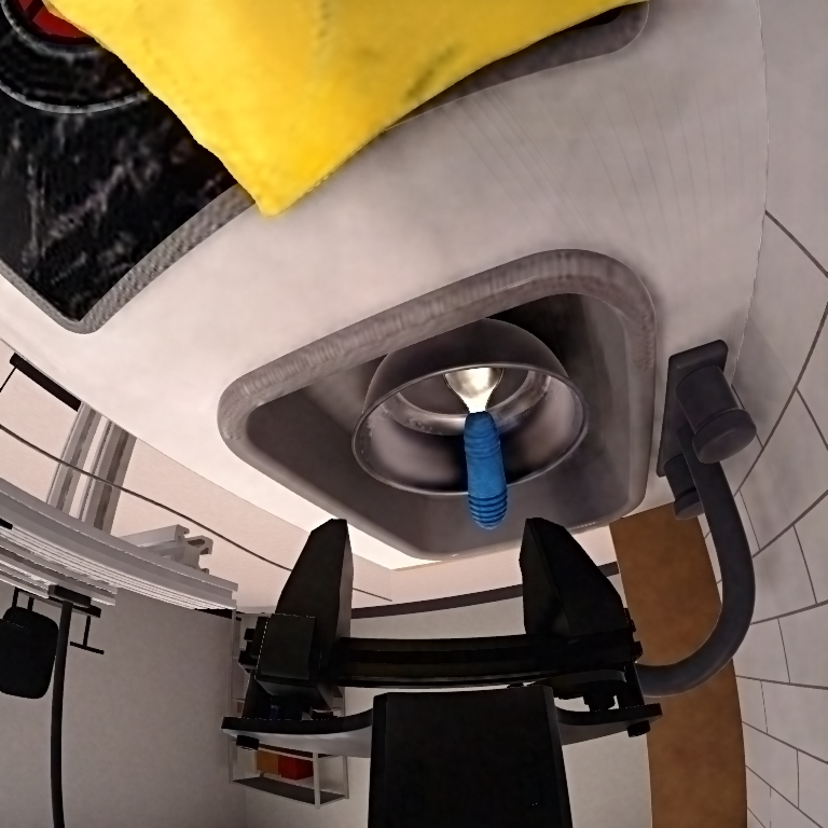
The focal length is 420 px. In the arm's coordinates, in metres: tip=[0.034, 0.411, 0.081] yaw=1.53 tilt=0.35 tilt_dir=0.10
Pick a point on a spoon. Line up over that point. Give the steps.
Spoon: pixel (481, 491)
Going straight down, the gripper lands at: (425, 375)
Error right in the picture ≈ 0.033 m
Error up in the picture ≈ -0.093 m
Picture right, in the arm's axes = (cos(yaw), sin(yaw)) = (cos(1.53), sin(1.53)) = (0.041, 0.999)
Picture up, in the arm's axes = (-sin(yaw), cos(yaw)) = (-0.999, 0.041)
Move = error right * picture right + error up * picture up = 0.033 * (0.041, 0.999) + (-0.093) * (-0.999, 0.041) = (0.094, 0.029) m
New position = tip + move = (0.034, 0.411) + (0.094, 0.029) = (0.128, 0.440) m
Length of the move = sqrt(0.094^2 + 0.029^2) = 0.098 m
Lined up to begin with (within 0.02 m)? 0.098 >= 0.02, so no
